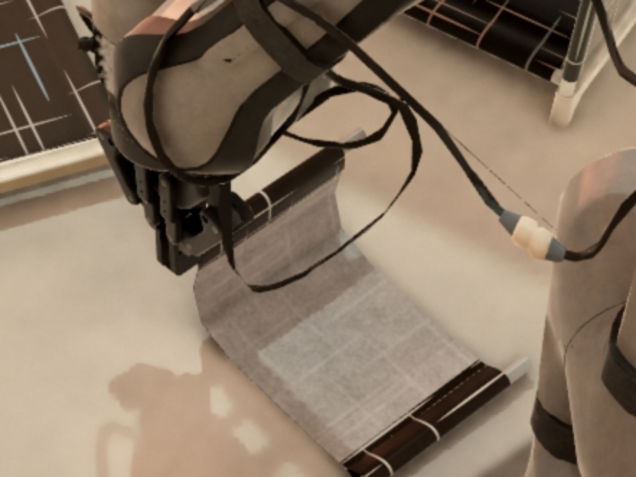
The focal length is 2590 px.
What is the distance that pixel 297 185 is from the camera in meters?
1.790

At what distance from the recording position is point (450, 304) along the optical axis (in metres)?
1.855

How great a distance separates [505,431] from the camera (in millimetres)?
1791

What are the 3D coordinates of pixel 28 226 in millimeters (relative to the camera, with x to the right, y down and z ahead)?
(-208, -8, 1865)

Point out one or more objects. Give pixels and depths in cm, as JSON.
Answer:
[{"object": "partly rolled sheet", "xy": [378, 385], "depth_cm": 180.1}]

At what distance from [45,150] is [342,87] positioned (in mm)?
470

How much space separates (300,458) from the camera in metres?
1.762

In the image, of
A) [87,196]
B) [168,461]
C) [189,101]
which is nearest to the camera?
[189,101]

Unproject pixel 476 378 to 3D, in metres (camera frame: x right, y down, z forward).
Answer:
(0.110, 0.097, 1.802)

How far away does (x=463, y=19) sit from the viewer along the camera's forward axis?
6.518 ft

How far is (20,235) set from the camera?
186.0 cm

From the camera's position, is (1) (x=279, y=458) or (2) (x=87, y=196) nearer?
(1) (x=279, y=458)

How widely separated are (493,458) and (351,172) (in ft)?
0.875

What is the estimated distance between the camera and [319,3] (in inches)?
52.61

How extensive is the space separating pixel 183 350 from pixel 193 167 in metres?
0.349

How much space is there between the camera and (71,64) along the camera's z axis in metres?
1.931

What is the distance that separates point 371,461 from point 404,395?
0.065 m

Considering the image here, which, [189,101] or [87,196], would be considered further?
[87,196]
